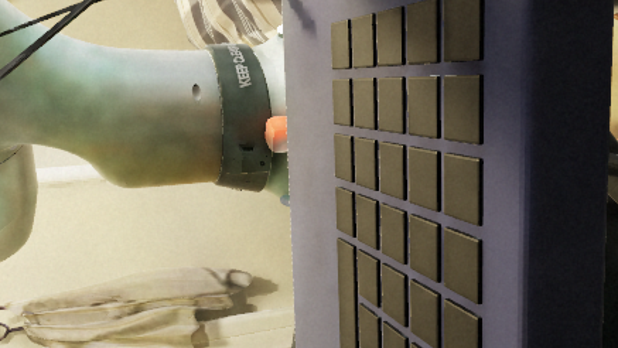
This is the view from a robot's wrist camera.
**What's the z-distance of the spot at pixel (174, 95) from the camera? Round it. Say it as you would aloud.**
twenty inches

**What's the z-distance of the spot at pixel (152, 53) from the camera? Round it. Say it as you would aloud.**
twenty-one inches

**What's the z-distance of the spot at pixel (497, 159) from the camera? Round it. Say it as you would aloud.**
six inches

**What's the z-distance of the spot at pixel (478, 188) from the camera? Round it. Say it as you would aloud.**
six inches

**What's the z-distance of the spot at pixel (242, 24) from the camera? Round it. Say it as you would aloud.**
fifty-six inches

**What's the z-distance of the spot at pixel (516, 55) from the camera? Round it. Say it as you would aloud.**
five inches

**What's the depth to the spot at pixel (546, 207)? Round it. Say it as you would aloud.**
five inches

